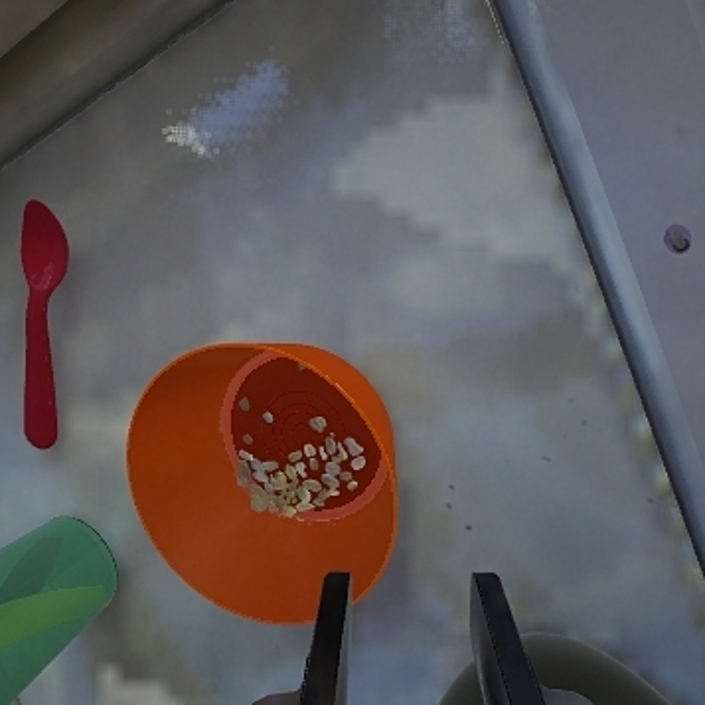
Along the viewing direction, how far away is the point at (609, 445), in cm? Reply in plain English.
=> Roughly 16.4cm.
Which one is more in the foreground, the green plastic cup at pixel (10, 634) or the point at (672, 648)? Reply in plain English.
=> Looks like the point at (672, 648).
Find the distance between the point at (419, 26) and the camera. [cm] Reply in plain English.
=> Estimated at 14.1cm.
